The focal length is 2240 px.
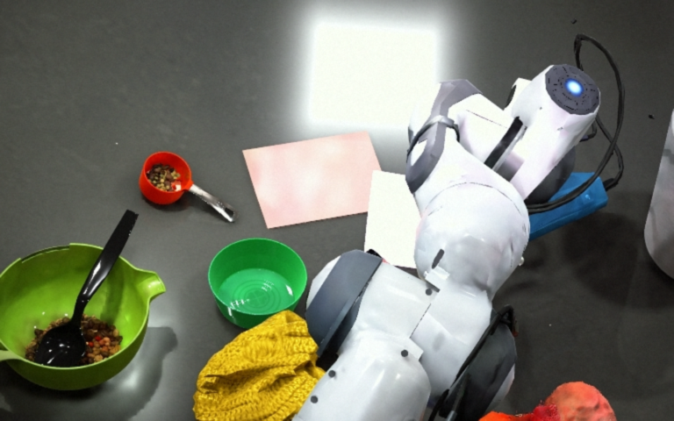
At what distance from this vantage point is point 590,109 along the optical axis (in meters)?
2.518

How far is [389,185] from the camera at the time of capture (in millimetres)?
2874

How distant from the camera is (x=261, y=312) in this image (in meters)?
2.724

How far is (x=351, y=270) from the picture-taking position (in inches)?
85.99

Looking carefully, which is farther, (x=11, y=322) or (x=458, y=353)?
(x=11, y=322)

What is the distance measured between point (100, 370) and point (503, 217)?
1.876ft

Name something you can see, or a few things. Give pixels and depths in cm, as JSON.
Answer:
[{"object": "napkin", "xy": [300, 175], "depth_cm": 287.6}, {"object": "small red measuring cup", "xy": [162, 195], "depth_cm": 280.6}, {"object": "green container", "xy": [246, 284], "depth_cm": 275.2}, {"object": "black spoon", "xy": [62, 346], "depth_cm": 265.0}]

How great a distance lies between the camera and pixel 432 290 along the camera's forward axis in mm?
2200

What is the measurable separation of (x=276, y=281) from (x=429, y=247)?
0.573 m

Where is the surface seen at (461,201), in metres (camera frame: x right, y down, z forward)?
(0.124, -0.009, 2.244)

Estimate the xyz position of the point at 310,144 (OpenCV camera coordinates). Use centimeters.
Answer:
(-3.5, -8.6, 291.3)

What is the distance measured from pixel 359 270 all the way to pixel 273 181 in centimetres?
69.7

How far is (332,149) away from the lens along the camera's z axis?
9.544 feet

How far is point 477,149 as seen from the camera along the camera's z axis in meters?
2.503

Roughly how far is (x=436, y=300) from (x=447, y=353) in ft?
0.183

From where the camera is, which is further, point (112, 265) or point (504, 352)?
point (112, 265)

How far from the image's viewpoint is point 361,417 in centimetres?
208.2

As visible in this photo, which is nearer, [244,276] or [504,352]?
[504,352]
